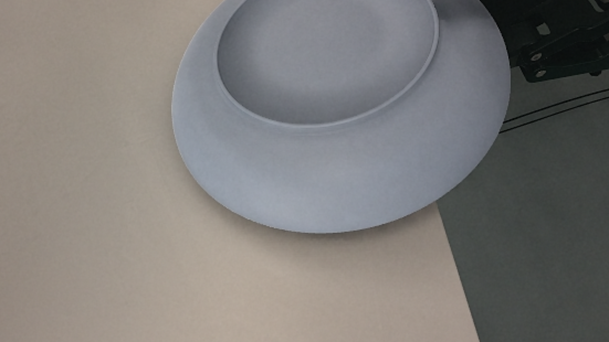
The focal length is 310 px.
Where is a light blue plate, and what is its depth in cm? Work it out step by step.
Pixel: (302, 100)
Endpoints: (177, 145), (502, 37)
Apparent span = sqrt((502 - 177)^2 + (145 - 37)^2) = 342 px
Real span ≈ 17.3 cm
Distance from the camera = focal length * real span / apparent span = 310 * 17.3 / 342 = 15.7 cm
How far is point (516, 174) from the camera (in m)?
1.00
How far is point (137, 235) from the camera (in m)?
0.16
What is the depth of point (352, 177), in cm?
13.2
